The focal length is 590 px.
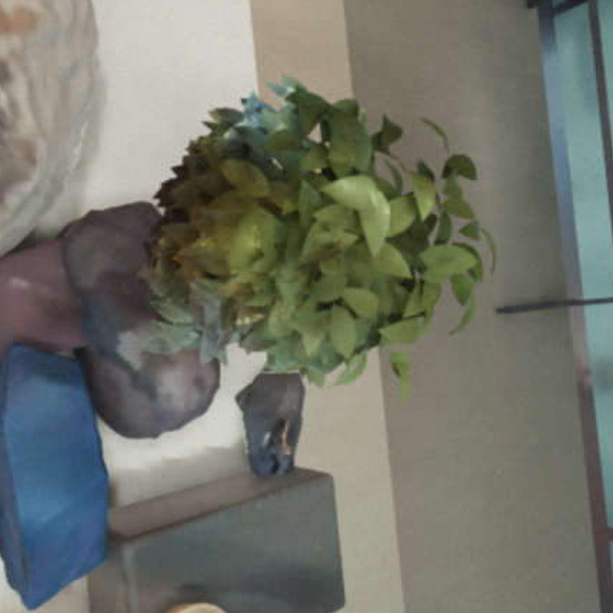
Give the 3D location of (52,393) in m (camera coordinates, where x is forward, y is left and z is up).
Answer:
(0.396, 0.173, -0.059)

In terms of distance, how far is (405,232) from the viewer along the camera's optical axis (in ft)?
1.342

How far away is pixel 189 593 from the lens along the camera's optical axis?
441mm

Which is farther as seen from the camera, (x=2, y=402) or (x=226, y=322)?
(x=2, y=402)

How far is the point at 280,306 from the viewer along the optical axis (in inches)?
13.46

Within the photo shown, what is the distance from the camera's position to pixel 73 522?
1.274ft

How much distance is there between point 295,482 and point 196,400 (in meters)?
0.121

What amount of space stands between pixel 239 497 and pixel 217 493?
0.091ft

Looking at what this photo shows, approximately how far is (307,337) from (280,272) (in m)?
0.041

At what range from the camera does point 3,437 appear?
373 mm

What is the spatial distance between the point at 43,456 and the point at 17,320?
100 millimetres

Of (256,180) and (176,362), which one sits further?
(176,362)

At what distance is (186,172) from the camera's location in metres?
0.385

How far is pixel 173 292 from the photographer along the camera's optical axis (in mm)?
378

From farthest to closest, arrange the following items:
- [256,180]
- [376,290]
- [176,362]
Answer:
[176,362], [376,290], [256,180]

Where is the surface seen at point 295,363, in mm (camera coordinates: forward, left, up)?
(439, 9, -43)

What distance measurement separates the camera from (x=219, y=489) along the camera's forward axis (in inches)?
20.60

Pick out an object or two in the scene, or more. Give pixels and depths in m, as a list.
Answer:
- dark grey box [252, 535]: 0.480 m
- blue faceted block [35, 477]: 0.371 m
- potted plant [247, 237]: 0.332 m
